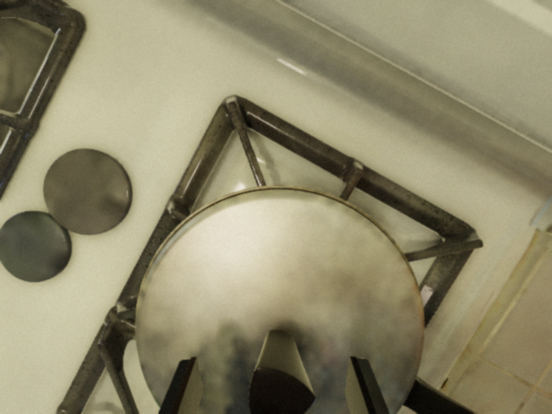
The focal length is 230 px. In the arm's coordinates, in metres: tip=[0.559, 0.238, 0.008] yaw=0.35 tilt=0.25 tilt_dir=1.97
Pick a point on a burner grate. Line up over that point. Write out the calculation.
Burner grate: at (115, 343)
Going straight down, the gripper lands at: (275, 333)
Gap right in the picture ≈ -0.143 m
Gap up in the picture ≈ -0.062 m
Picture right, in the arm's axes = (cos(yaw), sin(yaw)) = (cos(0.35), sin(0.35)) = (0.939, 0.343)
Picture up, in the arm's axes = (-sin(yaw), cos(yaw)) = (-0.343, 0.939)
Move = gap right * picture right + gap up * picture up = -0.143 * (0.939, 0.343) + (-0.062) * (-0.343, 0.939) = (-0.113, -0.107) m
Goal = tip + move = (0.559, 0.238) + (-0.113, -0.107) = (0.446, 0.131) m
Length of the move = sqrt((-0.113)^2 + (-0.107)^2) = 0.156 m
Already lined up (within 0.02 m)? 0.156 >= 0.02, so no
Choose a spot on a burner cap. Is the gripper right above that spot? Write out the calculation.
Burner cap: at (84, 201)
Going straight down, the gripper lands at: (275, 333)
Gap right in the picture ≈ -0.174 m
Gap up in the picture ≈ 0.063 m
Picture right, in the arm's axes = (cos(yaw), sin(yaw)) = (cos(0.35), sin(0.35)) = (0.939, 0.343)
Picture up, in the arm's axes = (-sin(yaw), cos(yaw)) = (-0.343, 0.939)
Move = gap right * picture right + gap up * picture up = -0.174 * (0.939, 0.343) + 0.063 * (-0.343, 0.939) = (-0.185, -0.001) m
Goal = tip + move = (0.559, 0.238) + (-0.185, -0.001) = (0.374, 0.237) m
Length of the move = sqrt((-0.185)^2 + (-0.001)^2) = 0.185 m
Lined up (within 0.02 m)? 0.185 >= 0.02, so no
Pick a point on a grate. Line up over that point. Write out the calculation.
Grate: at (61, 22)
Going straight down, the gripper lands at: (275, 333)
Gap right in the picture ≈ -0.185 m
Gap up in the picture ≈ 0.217 m
Picture right, in the arm's axes = (cos(yaw), sin(yaw)) = (cos(0.35), sin(0.35)) = (0.939, 0.343)
Picture up, in the arm's axes = (-sin(yaw), cos(yaw)) = (-0.343, 0.939)
Move = gap right * picture right + gap up * picture up = -0.185 * (0.939, 0.343) + 0.217 * (-0.343, 0.939) = (-0.248, 0.140) m
Goal = tip + move = (0.559, 0.238) + (-0.248, 0.140) = (0.311, 0.378) m
Length of the move = sqrt((-0.248)^2 + 0.140^2) = 0.285 m
Already lined up (within 0.02 m)? 0.285 >= 0.02, so no
